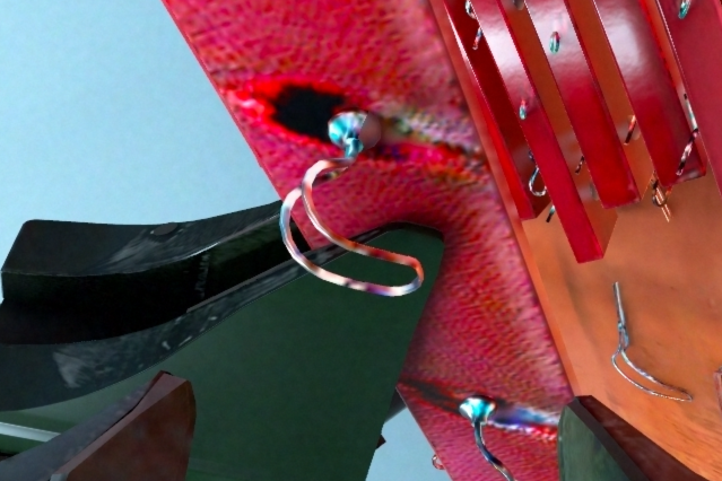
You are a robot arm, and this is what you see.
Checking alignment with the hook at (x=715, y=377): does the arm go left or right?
Hmm, right.
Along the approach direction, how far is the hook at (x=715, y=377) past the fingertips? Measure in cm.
I'd say 15.3 centimetres.
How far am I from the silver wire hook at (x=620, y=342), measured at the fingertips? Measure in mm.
Estimated at 332 millimetres.
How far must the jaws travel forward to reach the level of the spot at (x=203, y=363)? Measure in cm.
It's 2.7 centimetres.
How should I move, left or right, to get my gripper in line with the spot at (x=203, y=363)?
The spot at (x=203, y=363)? left.
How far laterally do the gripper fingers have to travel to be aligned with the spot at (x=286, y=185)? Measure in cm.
Something like 1.9 centimetres left.
